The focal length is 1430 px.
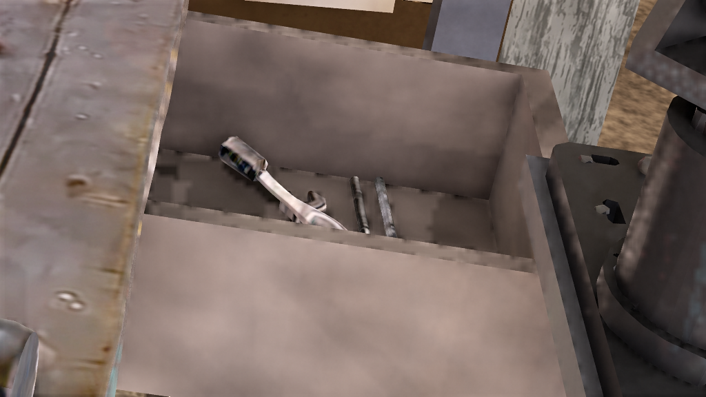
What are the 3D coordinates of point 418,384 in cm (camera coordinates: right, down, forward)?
(2.5, 7.0, 54.1)

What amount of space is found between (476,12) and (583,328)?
508 millimetres

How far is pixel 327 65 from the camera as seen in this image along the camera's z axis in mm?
667

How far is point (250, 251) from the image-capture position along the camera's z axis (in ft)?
1.678

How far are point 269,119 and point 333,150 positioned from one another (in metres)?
0.034

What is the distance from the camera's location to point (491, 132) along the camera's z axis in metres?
0.685

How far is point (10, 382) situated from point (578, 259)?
0.186 m

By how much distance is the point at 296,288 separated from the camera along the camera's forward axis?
52.0 centimetres

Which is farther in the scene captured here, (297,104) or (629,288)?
(297,104)

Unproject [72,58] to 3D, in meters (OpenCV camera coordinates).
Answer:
(-0.097, -0.049, 0.495)

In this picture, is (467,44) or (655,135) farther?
(655,135)

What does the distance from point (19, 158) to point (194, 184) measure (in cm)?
23.6

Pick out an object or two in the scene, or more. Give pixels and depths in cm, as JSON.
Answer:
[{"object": "long metal rod", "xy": [380, 189], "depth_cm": 68.2}]

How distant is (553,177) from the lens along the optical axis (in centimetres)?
47.0

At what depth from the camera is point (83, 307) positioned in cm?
37.1

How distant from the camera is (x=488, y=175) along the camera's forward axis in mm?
697

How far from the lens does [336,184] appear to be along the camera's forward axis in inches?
27.14

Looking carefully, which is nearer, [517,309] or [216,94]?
[517,309]
